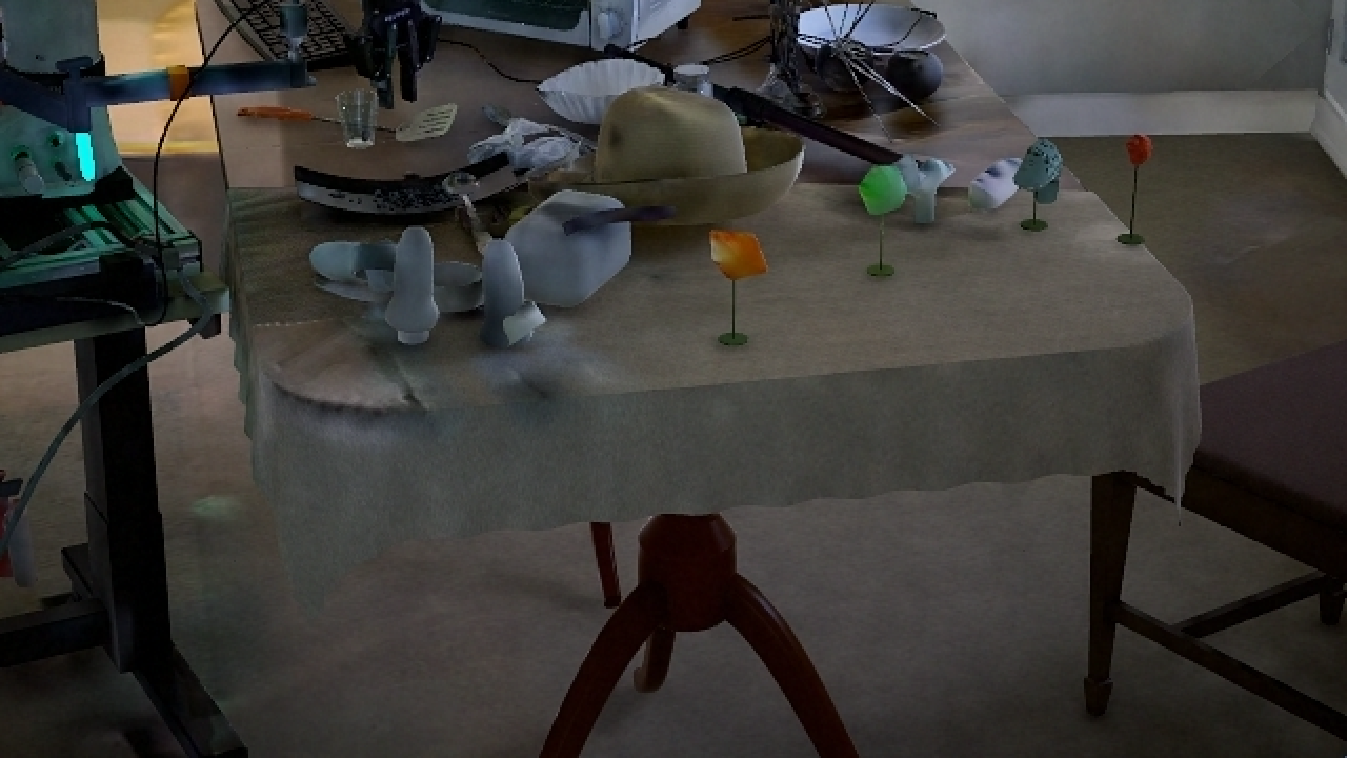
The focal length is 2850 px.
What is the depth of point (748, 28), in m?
4.005
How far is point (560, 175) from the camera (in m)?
3.432
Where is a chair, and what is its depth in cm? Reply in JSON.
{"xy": [1287, 449], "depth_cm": 352.2}
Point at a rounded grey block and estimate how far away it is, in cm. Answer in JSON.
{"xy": [569, 234], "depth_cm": 306.9}
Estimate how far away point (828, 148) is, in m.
3.568
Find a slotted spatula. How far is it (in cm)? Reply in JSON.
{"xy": [405, 129], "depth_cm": 361.0}
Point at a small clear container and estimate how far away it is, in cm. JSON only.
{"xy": [358, 127], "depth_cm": 355.4}
